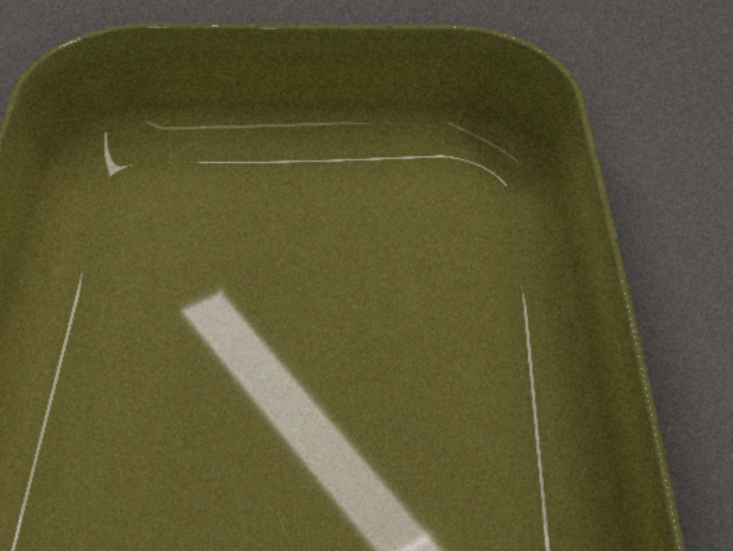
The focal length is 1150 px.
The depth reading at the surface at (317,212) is 18.1 cm.
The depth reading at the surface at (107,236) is 17.6 cm.
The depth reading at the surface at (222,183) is 18.5 cm.
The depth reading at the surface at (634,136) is 19.9 cm.
